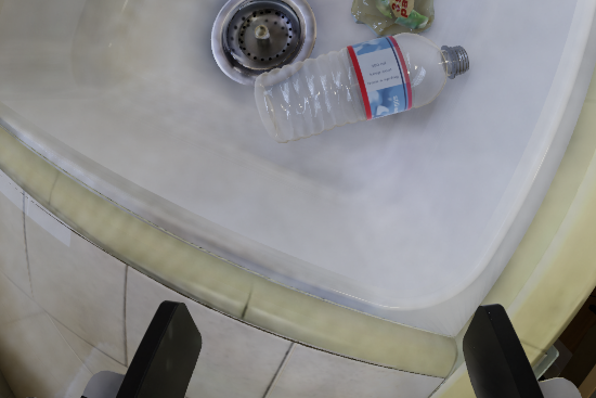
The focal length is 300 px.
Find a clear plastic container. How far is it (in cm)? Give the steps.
Position in the image: (284, 115)
Endpoints: (352, 44), (372, 119)
Apparent size = sqrt((372 - 352)^2 + (119 - 44)^2) = 78 px
Physical size: about 6.5 cm
Depth = focal length * physical size / apparent size = 300 * 6.5 / 78 = 25.0 cm
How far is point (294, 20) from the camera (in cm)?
28.3
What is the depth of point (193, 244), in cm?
16.2
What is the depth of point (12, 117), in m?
0.14
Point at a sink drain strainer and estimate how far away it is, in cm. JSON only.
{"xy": [262, 23], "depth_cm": 28.9}
